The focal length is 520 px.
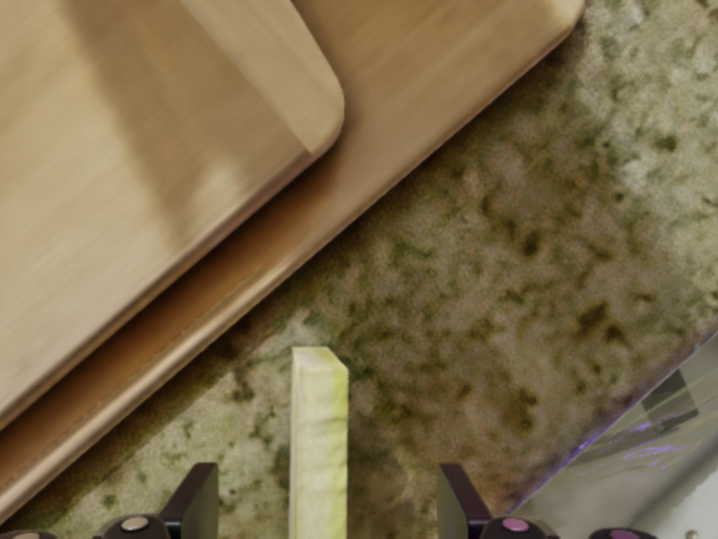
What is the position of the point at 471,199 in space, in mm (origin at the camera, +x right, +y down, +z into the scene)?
(54, -34, 254)

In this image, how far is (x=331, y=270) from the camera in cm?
25.0

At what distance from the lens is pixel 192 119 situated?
213 millimetres

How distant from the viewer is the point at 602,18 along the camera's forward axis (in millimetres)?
259

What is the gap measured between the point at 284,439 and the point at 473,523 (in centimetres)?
15.2

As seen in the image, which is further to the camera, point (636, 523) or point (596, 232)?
point (636, 523)

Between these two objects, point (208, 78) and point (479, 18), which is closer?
point (208, 78)

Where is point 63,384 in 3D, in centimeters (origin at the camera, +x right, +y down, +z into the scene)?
(-13.2, 5.1, 22.7)

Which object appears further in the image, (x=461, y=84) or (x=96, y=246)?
(x=461, y=84)

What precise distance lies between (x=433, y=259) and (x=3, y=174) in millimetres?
190

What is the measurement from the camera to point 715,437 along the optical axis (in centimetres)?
39.2

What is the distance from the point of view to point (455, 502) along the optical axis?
123 mm

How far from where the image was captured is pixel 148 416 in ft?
0.801

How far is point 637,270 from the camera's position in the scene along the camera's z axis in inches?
10.16

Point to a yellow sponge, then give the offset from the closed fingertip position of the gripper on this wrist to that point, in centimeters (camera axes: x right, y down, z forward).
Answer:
(313,425), offset (-0.7, -0.9, 3.2)

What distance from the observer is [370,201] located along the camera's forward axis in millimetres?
236

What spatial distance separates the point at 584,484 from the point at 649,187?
0.234m

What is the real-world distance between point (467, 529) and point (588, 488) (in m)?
0.327
